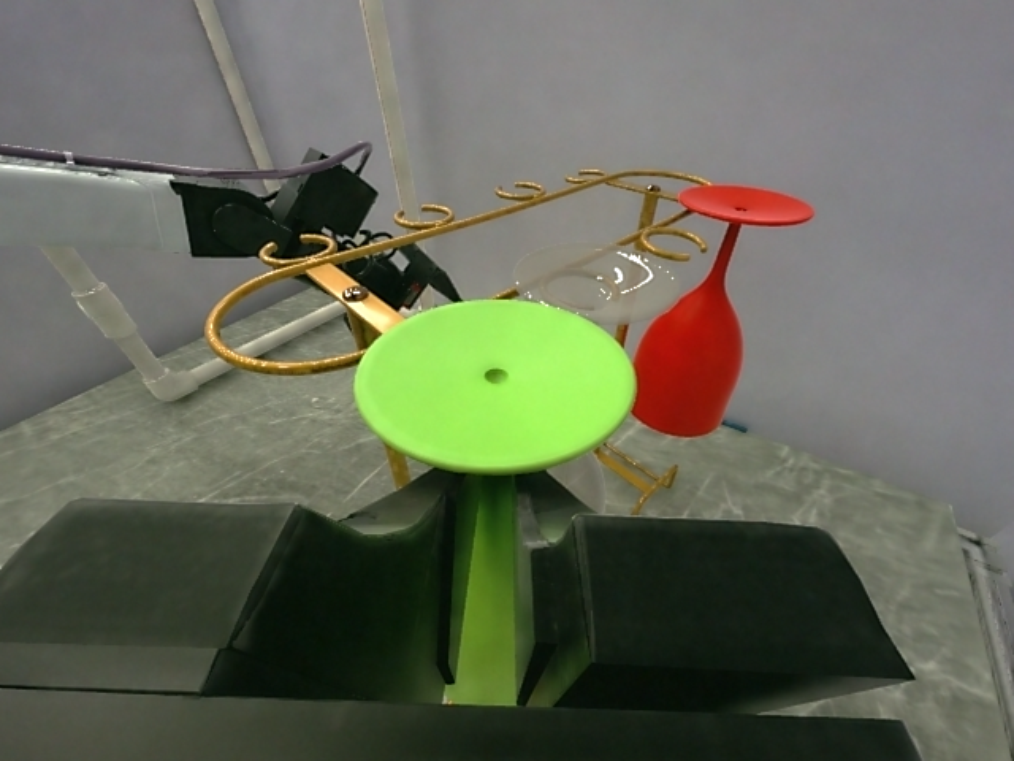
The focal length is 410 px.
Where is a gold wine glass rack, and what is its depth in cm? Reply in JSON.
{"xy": [331, 279], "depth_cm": 17.9}
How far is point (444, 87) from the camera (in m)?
0.54
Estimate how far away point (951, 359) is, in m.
0.40
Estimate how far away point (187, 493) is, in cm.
49.2
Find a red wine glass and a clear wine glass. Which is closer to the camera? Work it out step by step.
Red wine glass: pixel (693, 398), depth: about 30.1 cm
Clear wine glass: pixel (621, 286), depth: about 16.3 cm
Depths: 16.3 < 30.1
Answer: clear wine glass
